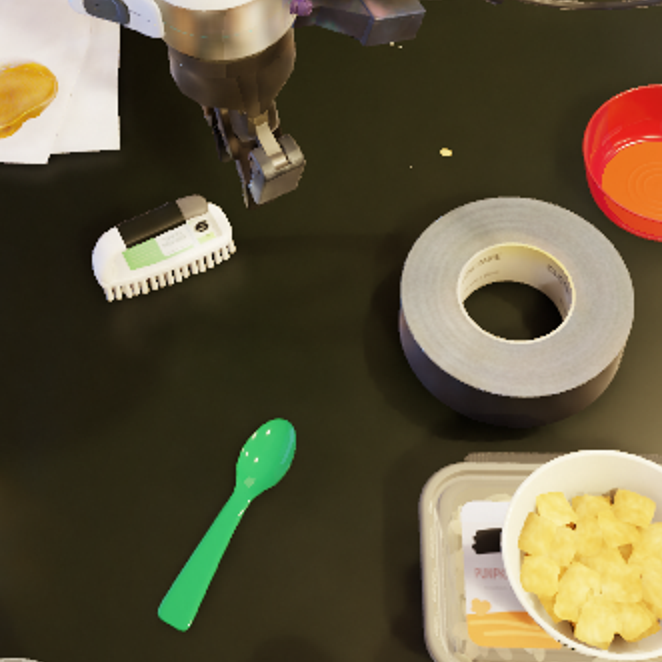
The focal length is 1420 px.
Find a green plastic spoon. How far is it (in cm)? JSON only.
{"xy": [271, 443], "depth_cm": 96.8}
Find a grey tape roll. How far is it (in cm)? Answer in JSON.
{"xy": [589, 363], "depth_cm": 92.3}
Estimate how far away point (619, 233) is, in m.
1.031
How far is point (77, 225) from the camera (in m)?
1.093
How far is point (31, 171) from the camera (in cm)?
112.8
